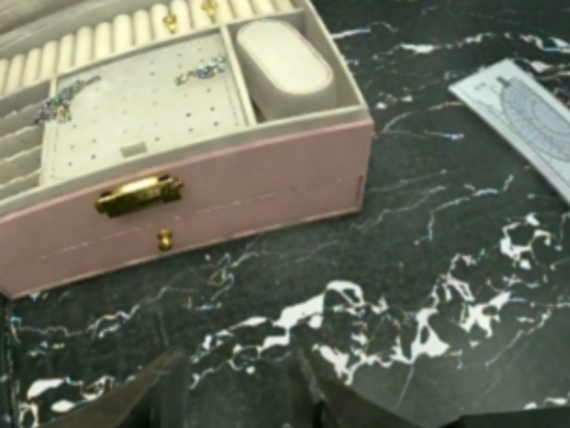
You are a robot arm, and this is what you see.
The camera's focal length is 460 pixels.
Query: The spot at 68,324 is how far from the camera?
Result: It's about 24.5 cm away.
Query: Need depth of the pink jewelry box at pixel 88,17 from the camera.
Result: About 28.4 cm.
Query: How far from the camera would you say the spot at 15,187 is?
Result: Depth: 20.8 cm.
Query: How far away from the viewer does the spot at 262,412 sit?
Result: Maybe 21.4 cm.
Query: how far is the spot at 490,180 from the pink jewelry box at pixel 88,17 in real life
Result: Best guess: 29.4 cm.
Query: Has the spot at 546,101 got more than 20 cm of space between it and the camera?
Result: yes
